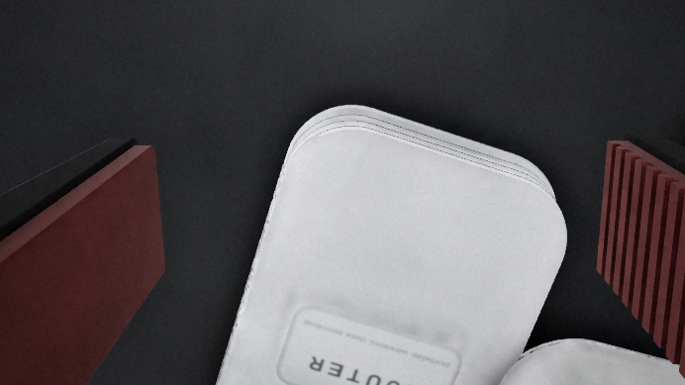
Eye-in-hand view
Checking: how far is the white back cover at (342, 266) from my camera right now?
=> 0.161 m.
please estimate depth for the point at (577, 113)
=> 0.167 m.
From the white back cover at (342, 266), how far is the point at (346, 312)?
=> 0.011 m.
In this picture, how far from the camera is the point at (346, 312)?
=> 0.164 m.
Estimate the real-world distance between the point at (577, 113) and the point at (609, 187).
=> 0.058 m.
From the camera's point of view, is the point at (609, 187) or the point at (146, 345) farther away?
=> The point at (146, 345).
